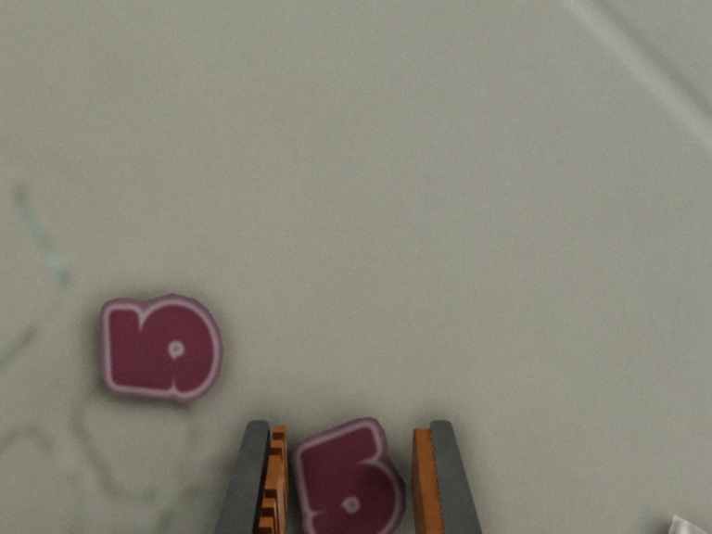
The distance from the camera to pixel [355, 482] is 0.143 m.
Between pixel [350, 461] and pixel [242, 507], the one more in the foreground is pixel [242, 507].
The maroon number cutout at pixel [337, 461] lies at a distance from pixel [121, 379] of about 0.045 m.
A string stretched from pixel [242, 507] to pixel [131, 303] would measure 0.050 m.
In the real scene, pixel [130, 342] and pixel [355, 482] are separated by 0.052 m, point to point.
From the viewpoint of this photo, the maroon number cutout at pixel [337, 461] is 0.143 m away.
